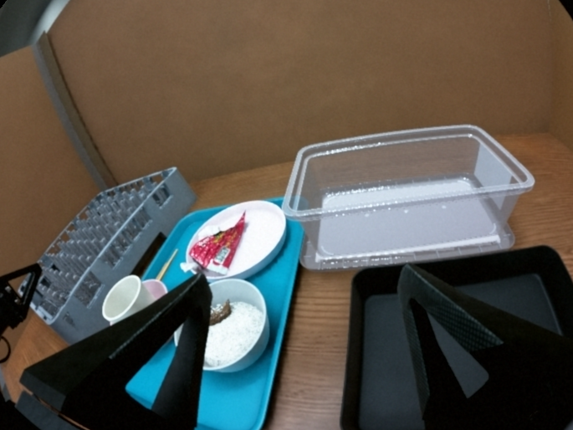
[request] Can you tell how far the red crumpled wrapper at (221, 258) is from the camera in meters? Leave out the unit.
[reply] 0.380
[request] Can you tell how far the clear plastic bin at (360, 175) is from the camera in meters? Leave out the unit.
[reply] 0.414
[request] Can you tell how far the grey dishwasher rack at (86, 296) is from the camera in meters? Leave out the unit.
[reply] 0.404
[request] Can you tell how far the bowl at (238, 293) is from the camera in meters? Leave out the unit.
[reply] 0.303
